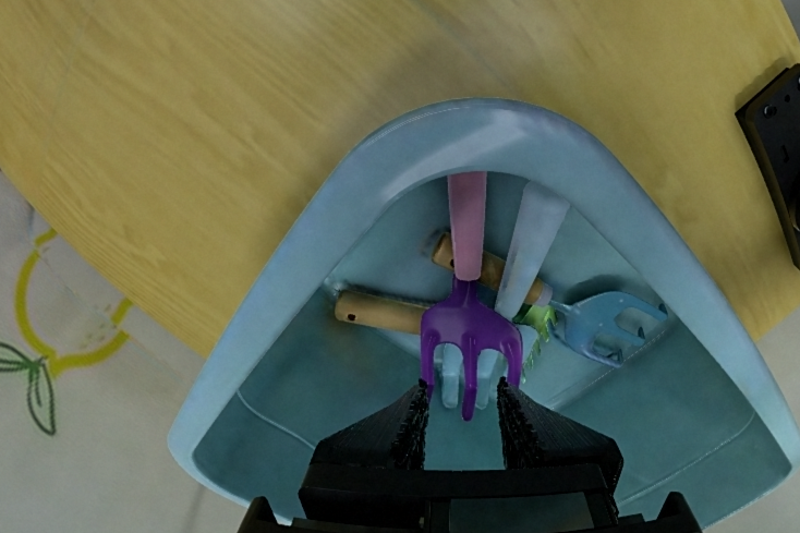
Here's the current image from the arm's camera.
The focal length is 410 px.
Query: What is the lateral distance, with direction, from the gripper tips to the purple rake at (x=464, y=329)?
Result: 0.3 centimetres to the right.
Query: What is the lateral distance, with direction, from the gripper tips to the point at (x=46, y=167)?
Result: 38.5 centimetres to the left.
Query: What is the lateral distance, with direction, from the gripper tips to the point at (x=137, y=136)?
Result: 24.4 centimetres to the left.
Query: How far ahead of the fingertips is the purple rake at (x=464, y=329), measured along the gripper's pointing direction?
Result: About 11.0 centimetres.
Query: i need the depth for the point at (x=46, y=167)
Result: About 24.4 centimetres.
Query: Teleop question: on the wrist feed, do I drive up or down to aim at the point at (x=46, y=167)?
Result: Up.
